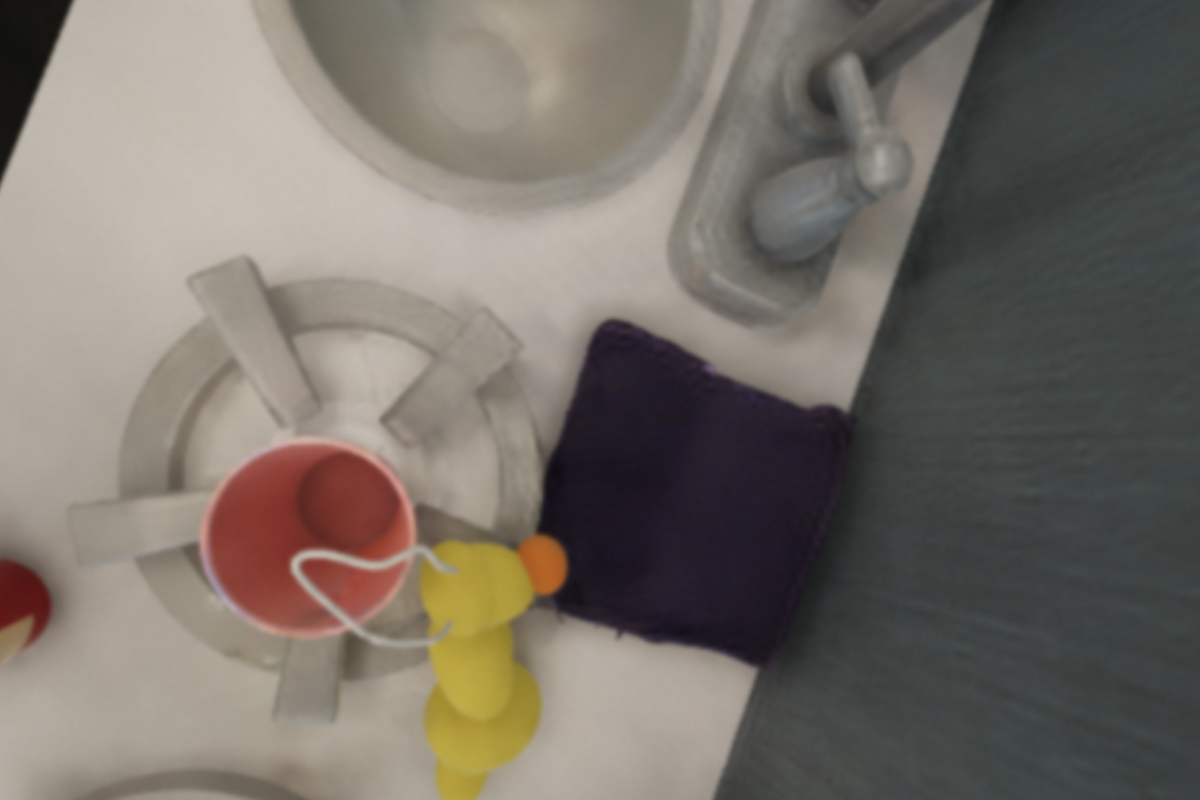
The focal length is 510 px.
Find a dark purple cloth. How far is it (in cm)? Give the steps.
Position in the image: (725, 494)
Edge pixels: (552, 454), (820, 552)
Apparent size = √((820 - 552)² + (552 - 454)²) = 285 px
True size ≈ 10.8 cm
Distance = focal length × true size / apparent size = 510 × 10.8 / 285 = 19.3 cm
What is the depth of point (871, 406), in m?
0.201
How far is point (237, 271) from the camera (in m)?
0.142
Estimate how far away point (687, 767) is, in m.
0.201
